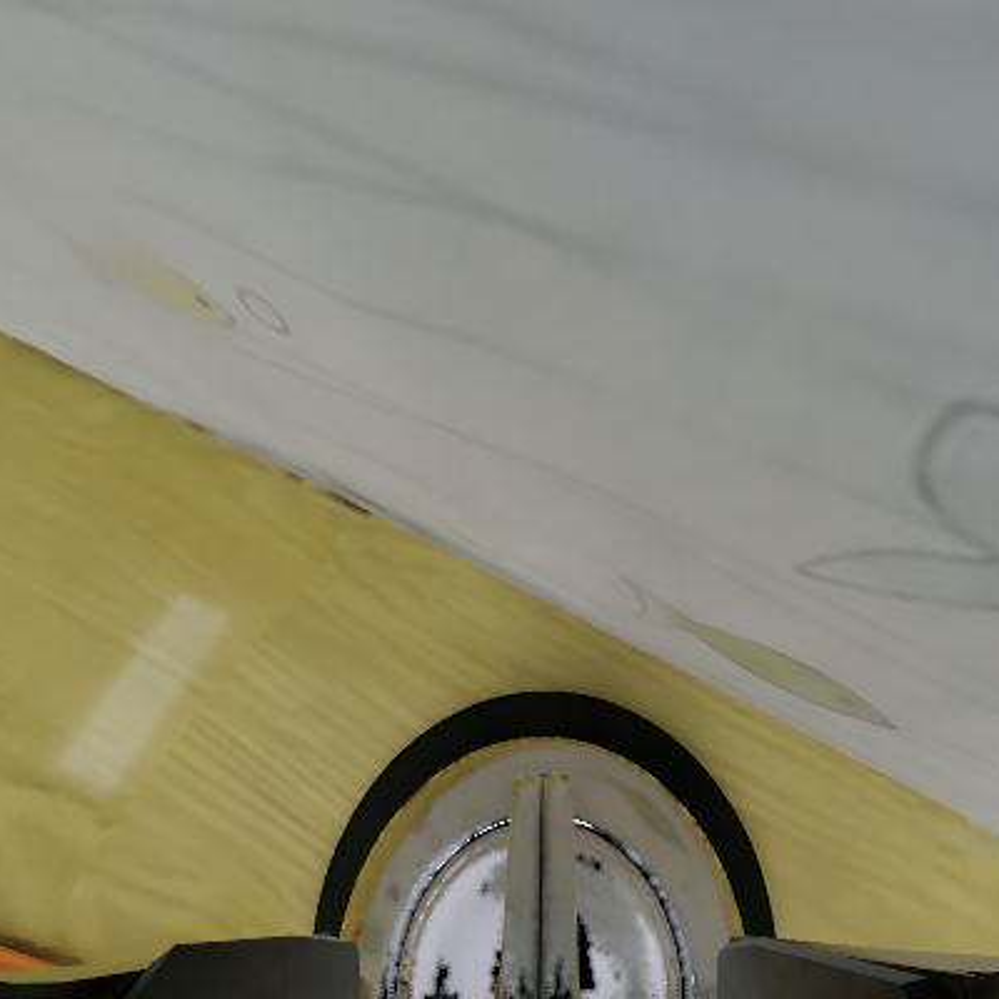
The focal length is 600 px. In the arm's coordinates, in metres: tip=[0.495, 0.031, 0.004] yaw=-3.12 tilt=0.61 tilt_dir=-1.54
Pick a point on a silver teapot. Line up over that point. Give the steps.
Silver teapot: at (550, 782)
Where the gripper would land: (537, 902)
Offset right in the picture ≈ 0.002 m
Offset up in the picture ≈ 0.022 m
Picture right, in the arm's axes = (cos(yaw), sin(yaw)) = (cos(-3.12), sin(-3.12)) = (-1.000, -0.022)
Picture up, in the arm's axes = (-sin(yaw), cos(yaw)) = (0.022, -1.000)
Move = offset right · picture right + offset up · picture up = 0.002 · (-1.000, -0.022) + 0.022 · (0.022, -1.000) = (-0.002, -0.022) m
Goal = tip + move = (0.495, 0.031) + (-0.002, -0.022) = (0.493, 0.009) m
Distance to move = √((-0.002)² + (-0.022)²) = 0.022 m
Lined up before the move (within 0.02 m)? 0.022 ≥ 0.02, so no
